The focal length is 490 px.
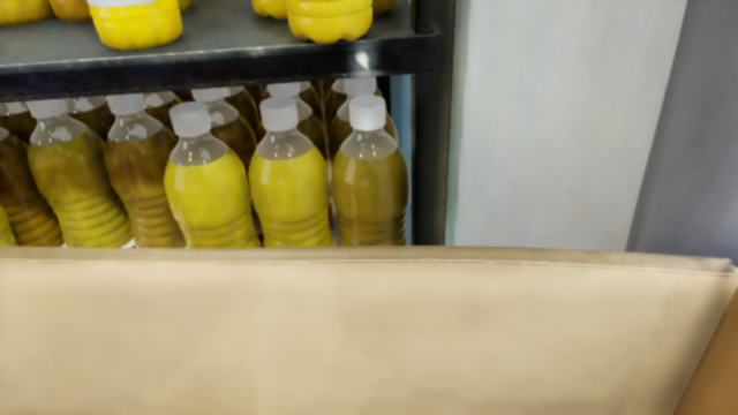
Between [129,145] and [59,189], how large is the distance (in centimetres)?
9.5

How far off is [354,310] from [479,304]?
0.131 ft

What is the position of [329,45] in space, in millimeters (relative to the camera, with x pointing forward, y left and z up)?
(368, 30, 120)

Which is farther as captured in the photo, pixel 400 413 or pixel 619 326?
pixel 400 413

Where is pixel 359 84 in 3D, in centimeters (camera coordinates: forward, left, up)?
(50.6, 1.0, 12.5)

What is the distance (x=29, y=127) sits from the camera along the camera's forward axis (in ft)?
1.909

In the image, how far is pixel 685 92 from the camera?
0.503ft

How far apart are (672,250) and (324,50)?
0.277 meters

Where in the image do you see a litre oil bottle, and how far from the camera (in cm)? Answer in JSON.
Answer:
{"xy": [373, 166], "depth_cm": 45.1}

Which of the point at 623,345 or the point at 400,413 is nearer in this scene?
the point at 623,345

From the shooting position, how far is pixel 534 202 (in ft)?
0.930

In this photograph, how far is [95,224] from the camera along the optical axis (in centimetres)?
55.5

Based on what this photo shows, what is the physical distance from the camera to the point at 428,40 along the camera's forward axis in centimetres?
37.4

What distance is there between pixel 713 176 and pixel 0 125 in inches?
26.95

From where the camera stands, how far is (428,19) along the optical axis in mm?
368

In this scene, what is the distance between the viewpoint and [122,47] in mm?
367

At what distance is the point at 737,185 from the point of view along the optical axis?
143 mm

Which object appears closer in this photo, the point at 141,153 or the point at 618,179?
the point at 618,179
